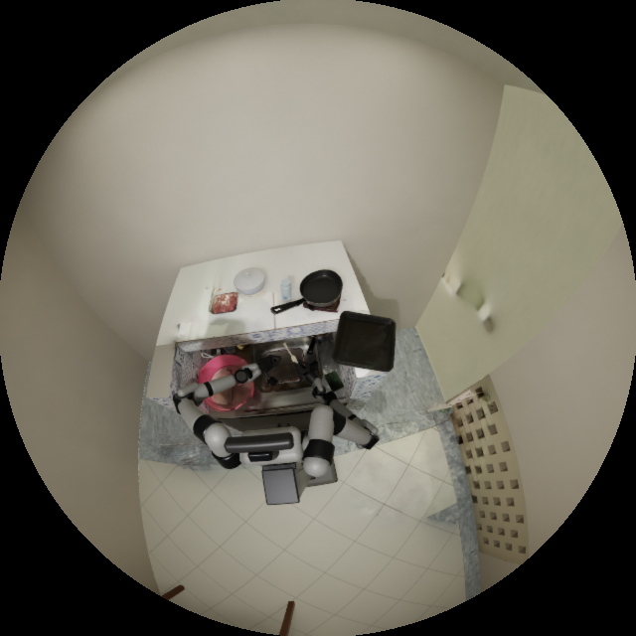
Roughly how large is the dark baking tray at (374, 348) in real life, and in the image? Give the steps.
Actual size ≈ 24.6 cm
Edge pixels: (336, 336), (395, 346)
Size in the image = √((395 - 336)² + (346 - 336)²) = 60 px
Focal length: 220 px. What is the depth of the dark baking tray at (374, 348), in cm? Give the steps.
Distance from the camera = focal length · actual size / size in the image = 220 · 24.6 / 60 = 90.2 cm
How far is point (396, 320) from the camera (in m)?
2.174
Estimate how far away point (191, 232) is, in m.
1.059
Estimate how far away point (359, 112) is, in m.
0.690
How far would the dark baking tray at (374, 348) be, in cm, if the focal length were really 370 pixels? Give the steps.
Distance from the camera = focal length · actual size / size in the image = 370 · 24.6 / 60 = 151.7 cm
